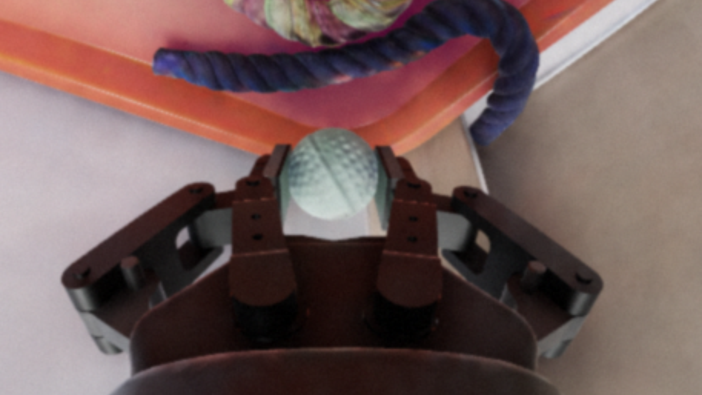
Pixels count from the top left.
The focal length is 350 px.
<question>teleop here, will the green ball fit between the pads at 1.8 cm open?</question>
<answer>No</answer>
<question>depth from camera for the green ball
Roughly is fine. Use a full sentence.</question>
<answer>The camera is separated from the green ball by 13 cm.</answer>
<question>i need the depth for the dark blue rope at (238, 71)
Roughly is fine. Use a full sentence.</question>
<answer>Relative to the camera, the dark blue rope at (238, 71) sits at a depth of 14 cm.</answer>
<question>How far would I have to move to get from the dark blue rope at (238, 71) to the green ball at (321, 188) in a straight line? Roughly is fine. Use a full sentence.</question>
<answer>The 3D distance between the dark blue rope at (238, 71) and the green ball at (321, 188) comes to 6 cm.</answer>
